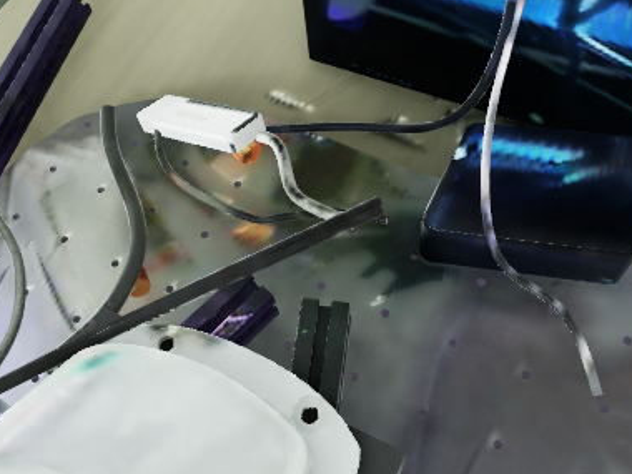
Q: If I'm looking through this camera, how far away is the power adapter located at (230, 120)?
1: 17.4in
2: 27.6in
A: 1
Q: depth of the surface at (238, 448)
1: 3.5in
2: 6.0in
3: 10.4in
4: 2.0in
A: 3
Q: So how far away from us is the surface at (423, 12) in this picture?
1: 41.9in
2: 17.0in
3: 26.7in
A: 2
